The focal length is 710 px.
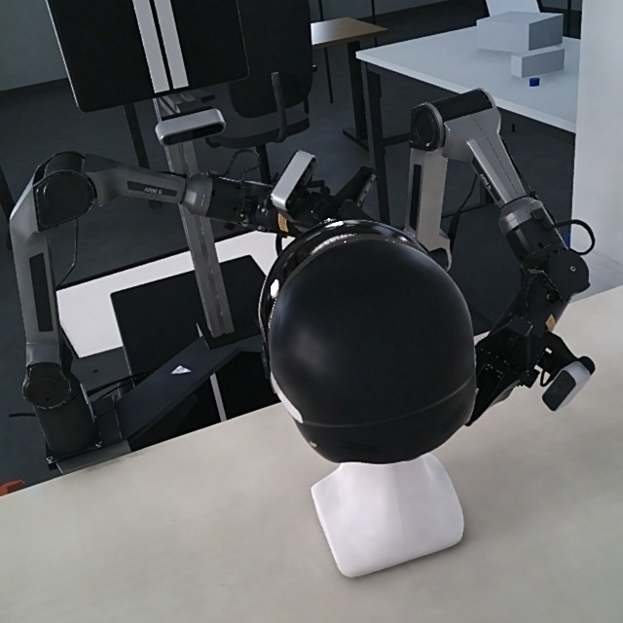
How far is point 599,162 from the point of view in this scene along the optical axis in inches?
52.40

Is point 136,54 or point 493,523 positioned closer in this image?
point 493,523

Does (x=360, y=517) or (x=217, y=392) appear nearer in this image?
(x=360, y=517)

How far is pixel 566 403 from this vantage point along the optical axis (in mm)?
801

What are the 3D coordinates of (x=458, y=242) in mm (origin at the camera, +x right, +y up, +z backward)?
(513, 240, -2494)

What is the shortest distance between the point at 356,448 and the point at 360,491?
0.14m

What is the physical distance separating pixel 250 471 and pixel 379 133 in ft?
5.56

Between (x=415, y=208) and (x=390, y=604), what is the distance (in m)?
0.56

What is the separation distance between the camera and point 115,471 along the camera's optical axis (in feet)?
3.43

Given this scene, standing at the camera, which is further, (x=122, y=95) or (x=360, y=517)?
(x=122, y=95)

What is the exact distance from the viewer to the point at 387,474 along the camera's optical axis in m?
0.78

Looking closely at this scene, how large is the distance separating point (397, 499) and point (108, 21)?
703 millimetres

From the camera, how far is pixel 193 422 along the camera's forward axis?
163.4 centimetres

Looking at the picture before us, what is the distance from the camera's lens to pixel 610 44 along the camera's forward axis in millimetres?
1217

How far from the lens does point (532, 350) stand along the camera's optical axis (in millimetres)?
770

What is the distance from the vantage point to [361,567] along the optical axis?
32.04 inches

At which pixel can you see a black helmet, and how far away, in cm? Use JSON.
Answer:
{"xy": [326, 316], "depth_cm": 65.3}

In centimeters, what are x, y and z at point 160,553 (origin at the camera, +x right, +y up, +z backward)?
(-19.1, -30.5, -89.9)
